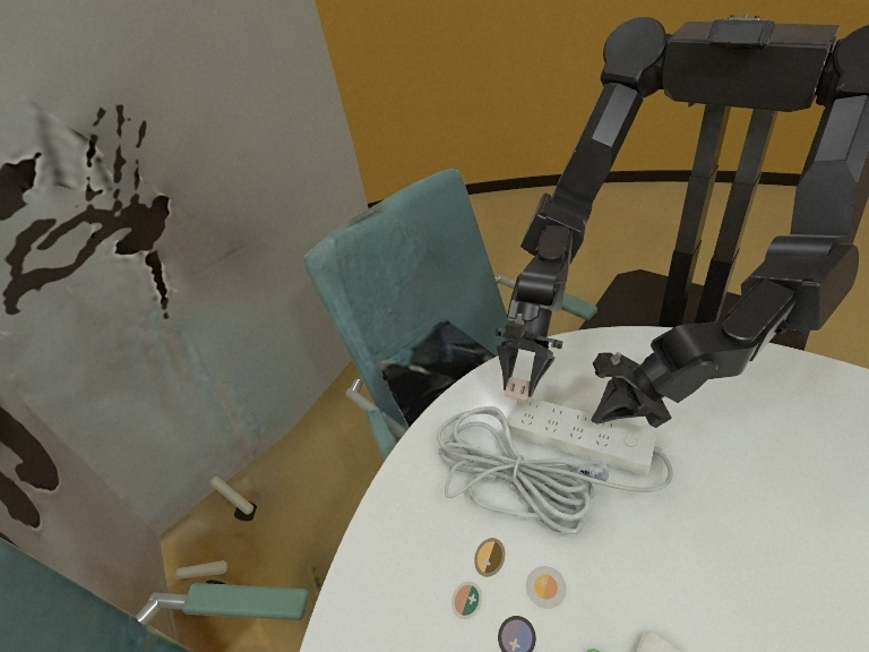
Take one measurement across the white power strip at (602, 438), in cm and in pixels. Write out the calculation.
Physical size ≈ 23.4 cm
Opposite edges: (512, 412), (657, 455)
Size in the image = √((657 - 512)² + (455 - 412)²) = 151 px
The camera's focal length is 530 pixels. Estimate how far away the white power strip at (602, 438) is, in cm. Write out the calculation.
Depth = focal length × physical size / size in the image = 530 × 23.4 / 151 = 82.1 cm
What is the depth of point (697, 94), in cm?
103.9
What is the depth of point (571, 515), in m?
0.74
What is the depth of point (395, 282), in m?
1.29
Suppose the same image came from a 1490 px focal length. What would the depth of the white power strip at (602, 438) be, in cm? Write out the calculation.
Depth = focal length × physical size / size in the image = 1490 × 23.4 / 151 = 230.9 cm
